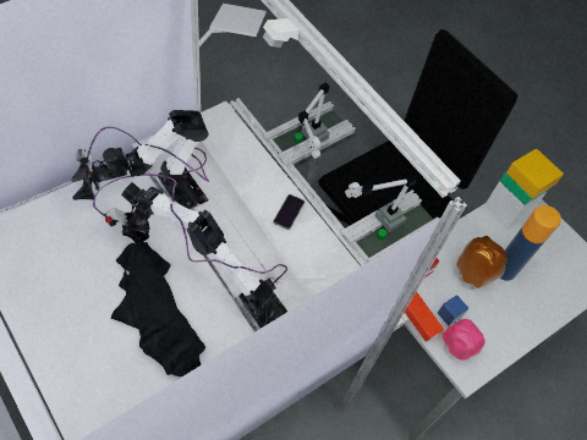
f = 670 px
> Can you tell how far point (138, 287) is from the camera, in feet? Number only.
7.8
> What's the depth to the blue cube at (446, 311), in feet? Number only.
7.8
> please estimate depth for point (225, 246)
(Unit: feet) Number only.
7.2
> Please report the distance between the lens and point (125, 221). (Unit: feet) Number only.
7.6
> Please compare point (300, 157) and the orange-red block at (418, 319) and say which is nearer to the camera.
orange-red block at (418, 319)
